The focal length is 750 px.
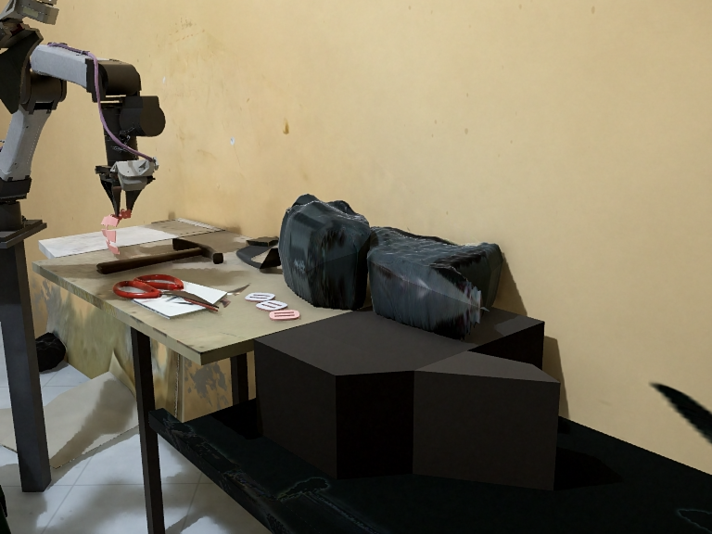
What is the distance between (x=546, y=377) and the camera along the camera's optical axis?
87.8cm

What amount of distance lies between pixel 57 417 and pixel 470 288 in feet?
5.399

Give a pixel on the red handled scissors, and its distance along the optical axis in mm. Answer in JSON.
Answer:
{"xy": [192, 298], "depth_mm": 1152}

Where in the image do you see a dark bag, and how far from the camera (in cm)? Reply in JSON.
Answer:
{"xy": [338, 281], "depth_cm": 111.3}

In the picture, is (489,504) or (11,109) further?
(11,109)

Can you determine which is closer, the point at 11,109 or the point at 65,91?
the point at 11,109

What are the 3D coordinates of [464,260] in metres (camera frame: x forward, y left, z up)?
(1.038, -0.149, 0.010)

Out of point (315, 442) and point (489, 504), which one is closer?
point (489, 504)

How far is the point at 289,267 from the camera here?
1.196 meters

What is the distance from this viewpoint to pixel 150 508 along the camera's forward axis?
1603 mm

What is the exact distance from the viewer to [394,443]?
922 mm

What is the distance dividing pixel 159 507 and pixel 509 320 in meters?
0.943

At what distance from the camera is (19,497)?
1.816m

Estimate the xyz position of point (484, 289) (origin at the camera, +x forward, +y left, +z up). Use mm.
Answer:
(1066, -183, -32)

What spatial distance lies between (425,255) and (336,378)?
0.261 meters

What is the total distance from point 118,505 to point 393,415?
3.696 feet

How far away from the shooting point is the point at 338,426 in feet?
2.970

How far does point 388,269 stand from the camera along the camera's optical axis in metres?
1.053

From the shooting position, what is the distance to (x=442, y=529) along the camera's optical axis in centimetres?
82.3
